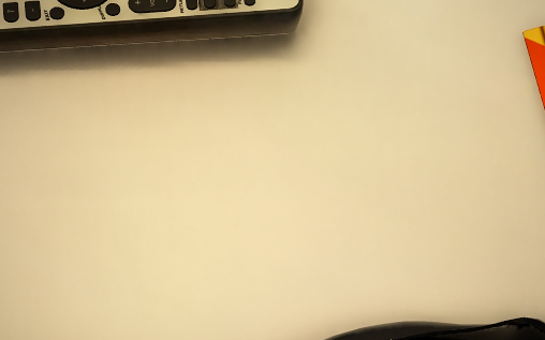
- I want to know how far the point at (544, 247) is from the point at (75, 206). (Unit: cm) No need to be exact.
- About 21 centimeters
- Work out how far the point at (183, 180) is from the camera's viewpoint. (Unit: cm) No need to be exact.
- About 109 centimeters
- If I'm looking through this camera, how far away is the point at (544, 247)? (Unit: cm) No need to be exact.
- About 108 centimeters
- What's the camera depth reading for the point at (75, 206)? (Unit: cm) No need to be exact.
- About 108 centimeters
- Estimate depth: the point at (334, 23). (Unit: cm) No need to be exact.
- About 115 centimeters
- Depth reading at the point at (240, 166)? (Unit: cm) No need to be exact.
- About 110 centimeters
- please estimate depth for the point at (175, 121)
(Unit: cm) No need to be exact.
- About 111 centimeters
